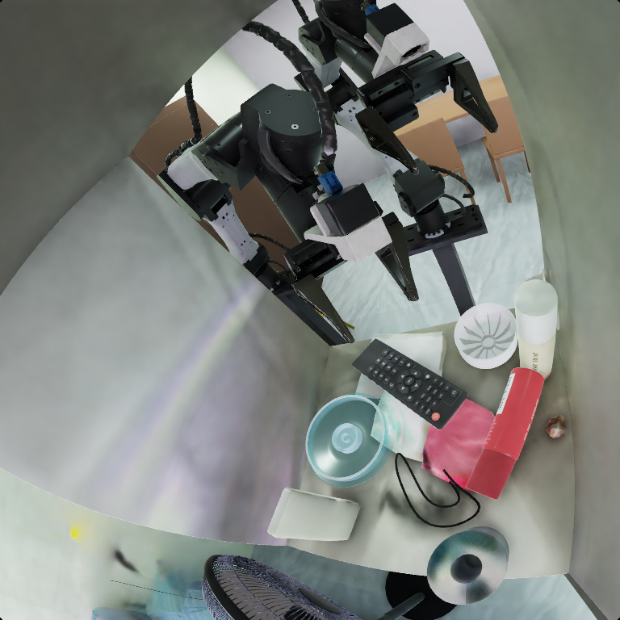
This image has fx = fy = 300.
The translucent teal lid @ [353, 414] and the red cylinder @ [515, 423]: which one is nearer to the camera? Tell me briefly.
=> Should be the red cylinder.
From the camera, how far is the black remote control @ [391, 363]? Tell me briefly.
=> The camera is 330 mm from the black remote control @ [391, 363].
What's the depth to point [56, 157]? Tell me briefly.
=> Estimated at 90 mm.
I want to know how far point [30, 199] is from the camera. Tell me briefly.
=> 95 mm.
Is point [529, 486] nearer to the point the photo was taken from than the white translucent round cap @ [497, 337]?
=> Yes
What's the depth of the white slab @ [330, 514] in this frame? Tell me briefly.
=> Approximately 230 mm.
